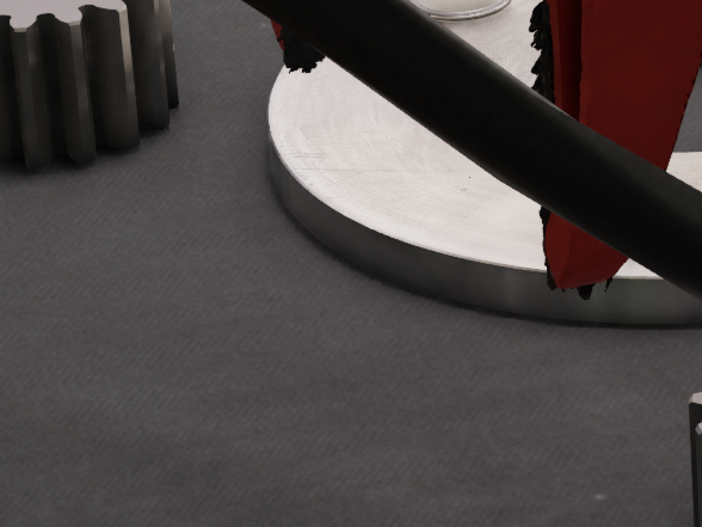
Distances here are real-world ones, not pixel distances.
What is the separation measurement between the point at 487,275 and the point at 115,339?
0.187 ft

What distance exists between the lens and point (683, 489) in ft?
2.248

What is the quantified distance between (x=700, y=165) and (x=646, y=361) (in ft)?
0.166

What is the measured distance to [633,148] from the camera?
0.561 meters

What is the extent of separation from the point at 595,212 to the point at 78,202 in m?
0.498

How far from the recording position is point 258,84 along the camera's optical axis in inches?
32.23

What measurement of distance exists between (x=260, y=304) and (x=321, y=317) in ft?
0.036

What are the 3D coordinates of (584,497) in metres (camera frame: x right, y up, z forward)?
(0.033, -0.033, 0.685)

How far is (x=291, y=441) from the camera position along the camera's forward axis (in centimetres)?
70.6

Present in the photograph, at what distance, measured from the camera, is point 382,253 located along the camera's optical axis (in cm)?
74.9

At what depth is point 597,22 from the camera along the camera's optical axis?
548 mm

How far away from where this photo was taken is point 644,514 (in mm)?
680

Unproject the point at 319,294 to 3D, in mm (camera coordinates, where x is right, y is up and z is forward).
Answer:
(-5, -5, 747)

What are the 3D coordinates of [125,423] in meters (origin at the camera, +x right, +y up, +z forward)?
(-0.033, -0.023, 0.715)

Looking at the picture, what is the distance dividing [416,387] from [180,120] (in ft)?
0.348

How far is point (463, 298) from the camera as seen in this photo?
74.1 cm

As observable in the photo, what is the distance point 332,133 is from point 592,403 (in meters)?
0.090

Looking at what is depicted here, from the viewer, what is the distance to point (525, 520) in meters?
0.681

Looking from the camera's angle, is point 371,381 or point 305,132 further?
point 305,132
